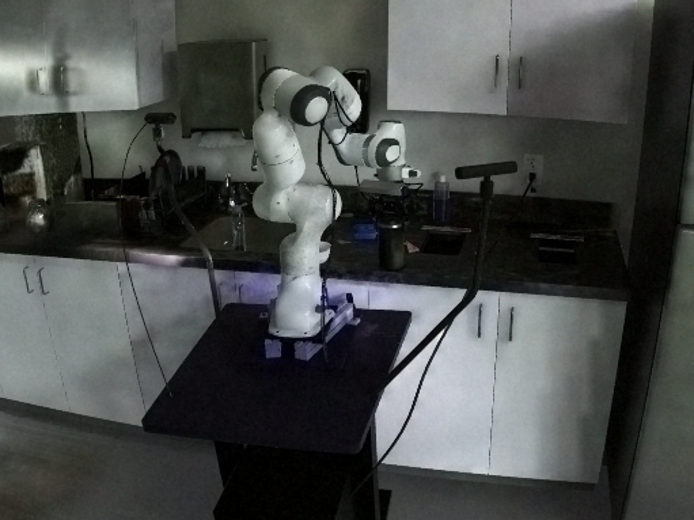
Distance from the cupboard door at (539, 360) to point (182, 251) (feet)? 4.2 feet
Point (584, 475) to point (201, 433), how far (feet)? 4.6 feet
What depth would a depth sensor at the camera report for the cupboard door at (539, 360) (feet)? 7.0 feet
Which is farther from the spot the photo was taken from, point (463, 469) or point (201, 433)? point (463, 469)
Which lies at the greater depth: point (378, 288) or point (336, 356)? point (378, 288)
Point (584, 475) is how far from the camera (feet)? 7.3 feet
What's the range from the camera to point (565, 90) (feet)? 6.8 feet
